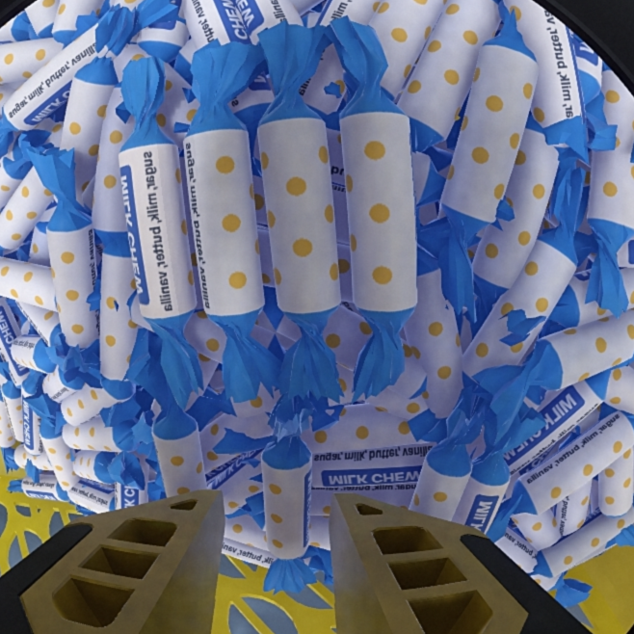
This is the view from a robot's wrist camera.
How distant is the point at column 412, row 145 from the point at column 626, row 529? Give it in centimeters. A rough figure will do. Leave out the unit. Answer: 13
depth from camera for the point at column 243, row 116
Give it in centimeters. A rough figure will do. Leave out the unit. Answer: 7
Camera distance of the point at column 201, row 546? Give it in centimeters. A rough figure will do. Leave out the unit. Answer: 7
